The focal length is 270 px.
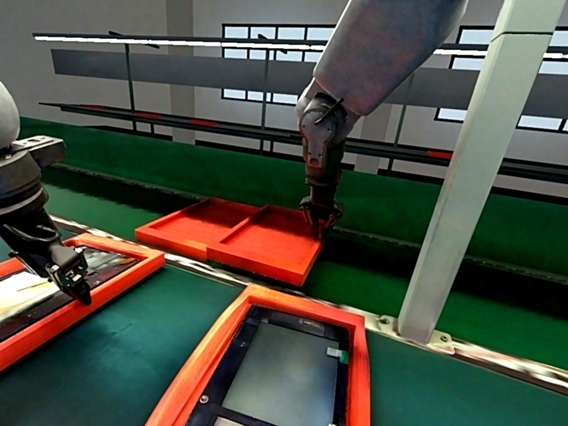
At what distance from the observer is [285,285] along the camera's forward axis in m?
0.574

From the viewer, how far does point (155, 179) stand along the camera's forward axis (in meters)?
1.180

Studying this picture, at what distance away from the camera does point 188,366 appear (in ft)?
1.127

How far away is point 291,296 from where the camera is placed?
1.591 ft

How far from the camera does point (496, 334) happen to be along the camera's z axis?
0.500 meters

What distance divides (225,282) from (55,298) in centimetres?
27.1

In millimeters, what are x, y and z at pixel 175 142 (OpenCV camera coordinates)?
(-855, -550, 2149)

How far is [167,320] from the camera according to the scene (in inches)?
17.61

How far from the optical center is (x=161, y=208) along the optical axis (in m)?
0.900

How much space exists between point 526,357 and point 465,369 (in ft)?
0.441

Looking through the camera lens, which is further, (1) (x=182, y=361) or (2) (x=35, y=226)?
(1) (x=182, y=361)

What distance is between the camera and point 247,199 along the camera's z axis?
1.045m

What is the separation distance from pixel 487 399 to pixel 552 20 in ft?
1.515

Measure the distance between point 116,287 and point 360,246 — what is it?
594mm

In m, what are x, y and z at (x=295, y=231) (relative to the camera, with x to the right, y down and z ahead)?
(0.031, 0.047, 0.716)

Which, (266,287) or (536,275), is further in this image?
(536,275)

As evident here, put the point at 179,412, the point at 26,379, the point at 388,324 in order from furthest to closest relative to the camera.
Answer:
1. the point at 388,324
2. the point at 26,379
3. the point at 179,412
